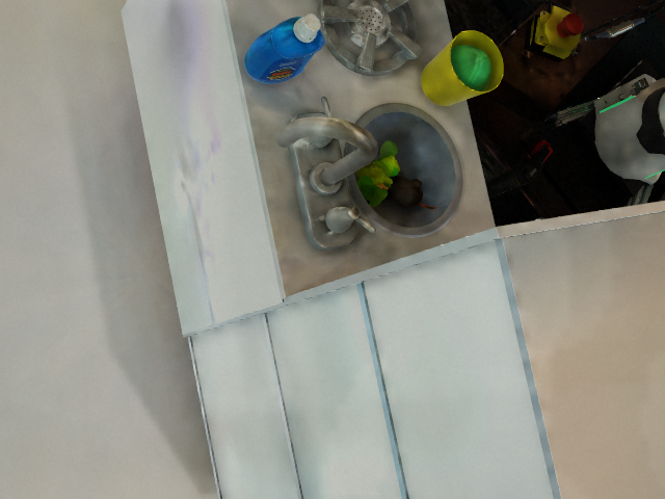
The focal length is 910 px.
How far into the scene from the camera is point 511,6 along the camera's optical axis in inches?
105.18

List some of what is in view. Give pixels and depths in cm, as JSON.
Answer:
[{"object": "blue bottle", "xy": [283, 48], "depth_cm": 94.7}, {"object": "yellow cup", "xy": [439, 90], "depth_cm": 109.4}, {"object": "stop button", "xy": [547, 43], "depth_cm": 162.4}]

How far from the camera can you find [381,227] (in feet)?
3.491

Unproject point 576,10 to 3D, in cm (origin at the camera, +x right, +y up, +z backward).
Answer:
(46.2, 45.3, -172.9)

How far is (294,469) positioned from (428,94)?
18.80 inches

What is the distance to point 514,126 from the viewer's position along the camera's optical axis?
5.294 ft

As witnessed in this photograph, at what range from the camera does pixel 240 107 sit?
1034mm

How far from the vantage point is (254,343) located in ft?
3.679

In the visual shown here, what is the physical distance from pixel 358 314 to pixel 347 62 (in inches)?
13.58

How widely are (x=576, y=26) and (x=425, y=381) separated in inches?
39.95

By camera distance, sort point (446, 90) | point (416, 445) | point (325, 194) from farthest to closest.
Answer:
point (446, 90) → point (325, 194) → point (416, 445)

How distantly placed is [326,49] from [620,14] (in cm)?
93.2

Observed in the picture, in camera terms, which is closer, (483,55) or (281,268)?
(281,268)

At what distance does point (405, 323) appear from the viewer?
80.5 centimetres

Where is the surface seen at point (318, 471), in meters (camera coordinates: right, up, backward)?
(-0.016, -0.245, -1.007)

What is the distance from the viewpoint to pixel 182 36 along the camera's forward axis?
116.6 centimetres

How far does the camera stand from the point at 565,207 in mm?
1629

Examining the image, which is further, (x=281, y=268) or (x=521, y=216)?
(x=521, y=216)
